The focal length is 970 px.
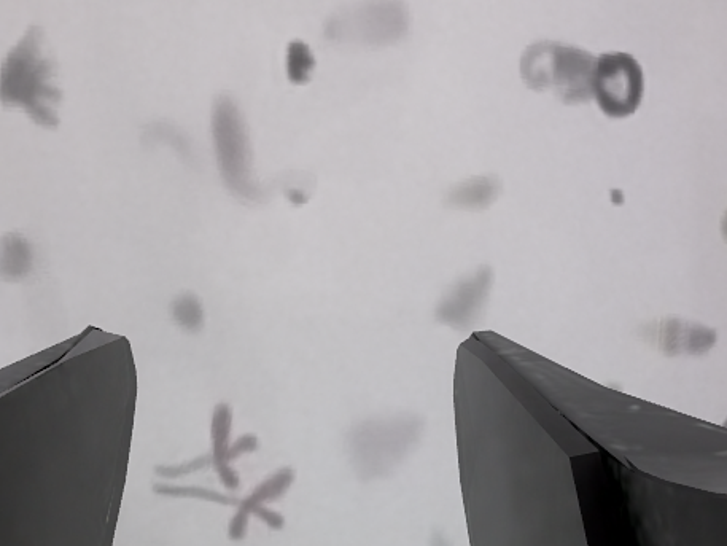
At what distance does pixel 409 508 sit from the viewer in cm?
26.7

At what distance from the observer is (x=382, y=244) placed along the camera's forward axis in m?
0.259

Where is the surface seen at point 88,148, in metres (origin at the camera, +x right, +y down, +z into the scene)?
(-0.066, -0.030, 0.229)

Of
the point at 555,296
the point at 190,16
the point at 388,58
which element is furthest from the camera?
the point at 555,296

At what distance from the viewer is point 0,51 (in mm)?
219

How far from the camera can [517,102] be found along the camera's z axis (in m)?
0.268

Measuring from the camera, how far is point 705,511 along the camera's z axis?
5.2 centimetres

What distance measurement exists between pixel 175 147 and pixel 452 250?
0.080m

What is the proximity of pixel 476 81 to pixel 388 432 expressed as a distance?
0.098 m

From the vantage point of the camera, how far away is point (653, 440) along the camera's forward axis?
70 mm

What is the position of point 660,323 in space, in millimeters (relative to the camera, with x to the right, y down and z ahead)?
(86, 15, 284)

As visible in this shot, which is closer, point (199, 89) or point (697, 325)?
point (199, 89)

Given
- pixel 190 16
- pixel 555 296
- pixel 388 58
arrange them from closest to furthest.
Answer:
1. pixel 190 16
2. pixel 388 58
3. pixel 555 296

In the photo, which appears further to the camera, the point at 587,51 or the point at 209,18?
the point at 587,51

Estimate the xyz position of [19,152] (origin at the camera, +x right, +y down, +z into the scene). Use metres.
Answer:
(-0.081, -0.028, 0.224)

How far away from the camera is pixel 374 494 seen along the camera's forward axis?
10.38 inches

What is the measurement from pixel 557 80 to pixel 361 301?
8.2cm

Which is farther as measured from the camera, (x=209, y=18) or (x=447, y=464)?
(x=447, y=464)

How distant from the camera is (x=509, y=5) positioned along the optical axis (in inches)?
10.36

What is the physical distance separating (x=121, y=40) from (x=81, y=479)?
0.149 meters

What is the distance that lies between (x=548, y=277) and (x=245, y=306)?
0.087 metres

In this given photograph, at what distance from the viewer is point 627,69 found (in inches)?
10.80

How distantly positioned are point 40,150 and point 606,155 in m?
0.153
